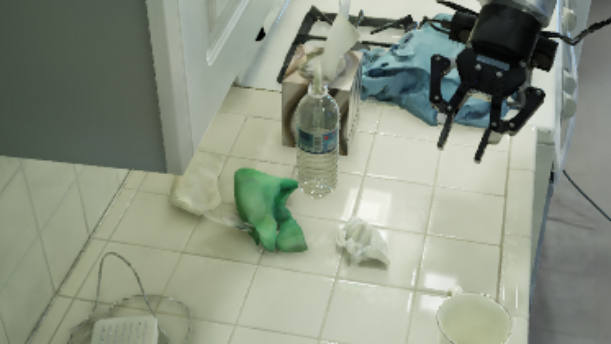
which one is more distant the tissue at (x=344, y=38) or the cabinet door at (x=212, y=2)
A: the tissue
B: the cabinet door
A: the tissue
How wide is the plastic water bottle at (x=321, y=117) where the fingers would close on it?
A: 208mm
B: 61mm
C: 113mm
B: 61mm
Which object has the greater depth, the white mug at (x=467, y=331) or the green cloth at (x=249, y=190)?
A: the white mug
B: the green cloth
B: the green cloth
Along the viewing direction, how far away is the plastic water bottle at (x=321, y=117)?
A: 1249mm
B: 2545mm
A: 1249mm
